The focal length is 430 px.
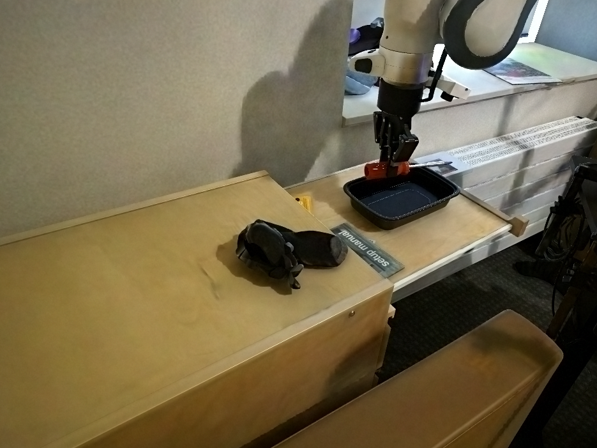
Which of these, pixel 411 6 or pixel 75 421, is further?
pixel 411 6

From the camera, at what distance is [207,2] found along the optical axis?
0.759 meters

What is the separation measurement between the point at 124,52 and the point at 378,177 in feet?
1.568

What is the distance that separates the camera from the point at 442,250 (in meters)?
0.761

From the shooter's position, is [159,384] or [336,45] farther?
[336,45]

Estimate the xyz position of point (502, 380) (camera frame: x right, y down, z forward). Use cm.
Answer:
(26.9, 20.6, 54.6)

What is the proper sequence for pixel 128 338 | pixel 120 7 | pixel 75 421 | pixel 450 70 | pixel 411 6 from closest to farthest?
pixel 75 421, pixel 128 338, pixel 411 6, pixel 120 7, pixel 450 70

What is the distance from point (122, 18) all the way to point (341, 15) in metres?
0.418

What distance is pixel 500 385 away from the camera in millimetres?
540

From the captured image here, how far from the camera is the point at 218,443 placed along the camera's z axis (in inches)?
23.07

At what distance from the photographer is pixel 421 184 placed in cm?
93.5

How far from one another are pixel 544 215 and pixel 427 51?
4.234 ft

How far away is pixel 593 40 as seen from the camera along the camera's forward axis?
5.333 ft

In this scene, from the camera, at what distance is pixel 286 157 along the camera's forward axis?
40.10 inches

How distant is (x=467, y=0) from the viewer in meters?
0.539

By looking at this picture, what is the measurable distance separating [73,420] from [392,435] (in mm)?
340

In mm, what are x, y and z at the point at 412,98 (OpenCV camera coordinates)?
(188, -206, 698)
